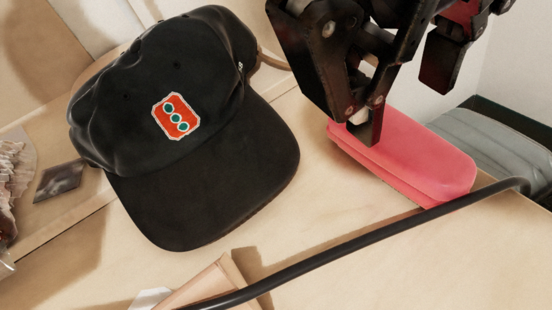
The camera's distance to the brown cord at 261,54 comes out to 35.5 cm.
The width across the black cap at 158,129 works out to 16.3 cm.
The black cap at 158,129 is at a depth of 26.7 cm.
A string stretched from the brown cord at 261,54 to the black cap at 158,129 would measure 15.1 cm.
